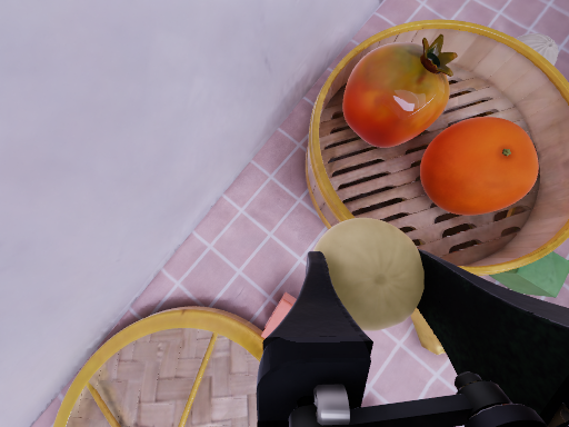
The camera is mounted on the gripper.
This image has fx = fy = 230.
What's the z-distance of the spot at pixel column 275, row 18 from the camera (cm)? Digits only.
15.3
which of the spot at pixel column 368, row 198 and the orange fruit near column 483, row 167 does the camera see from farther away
spot at pixel column 368, row 198
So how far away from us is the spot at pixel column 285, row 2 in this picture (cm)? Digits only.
15.2
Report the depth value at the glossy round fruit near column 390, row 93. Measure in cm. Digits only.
15.9
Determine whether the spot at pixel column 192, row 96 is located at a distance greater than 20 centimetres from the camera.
no
